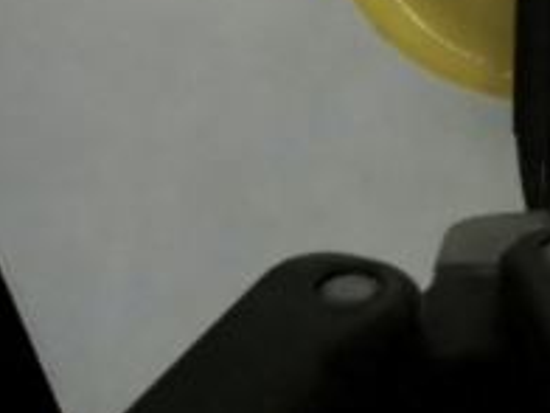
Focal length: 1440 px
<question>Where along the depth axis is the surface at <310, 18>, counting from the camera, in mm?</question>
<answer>~365 millimeters</answer>
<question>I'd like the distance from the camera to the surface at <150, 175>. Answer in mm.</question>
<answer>~391 millimeters</answer>
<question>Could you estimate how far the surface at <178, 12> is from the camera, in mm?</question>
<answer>~370 millimeters</answer>
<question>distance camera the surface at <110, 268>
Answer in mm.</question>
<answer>~405 millimeters</answer>
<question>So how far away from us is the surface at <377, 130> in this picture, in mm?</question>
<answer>~375 millimeters</answer>
